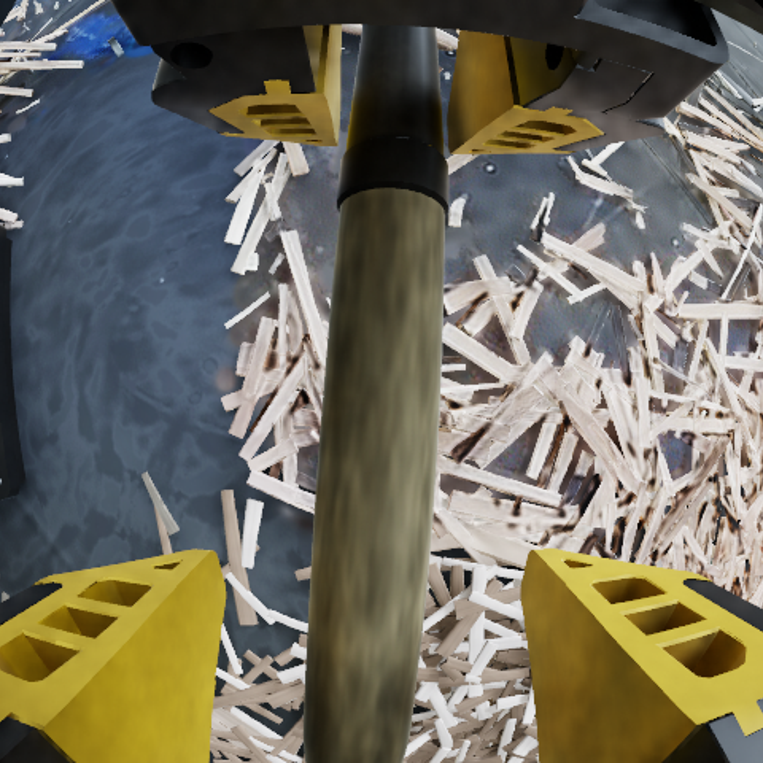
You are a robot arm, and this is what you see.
Fingertips to the wooden handled knife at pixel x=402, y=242: how far, in centimetres? Leave out the unit.

6.9

To get my fingers lined up with the spot at pixel x=426, y=485, which way and how far do I move sideways, in centimetres?

1.1 to the right

the depth at the spot at pixel x=7, y=383, in centimetres? Leave out the unit.

24.6

Along the approach vector, what's the offset from the TCP to the spot at pixel x=426, y=485, in centimetres? Leave out the unit.

1.0

Work out where to send the fingers, relative to themselves, to reach the spot at pixel x=48, y=169. Report lengths in centimetres.

25.2 to the left, 12.5 up, 23.8 forward

What's the gripper-frame vertical offset between the gripper's line and the spot at pixel x=426, y=485, in centimetres?

1.5 up

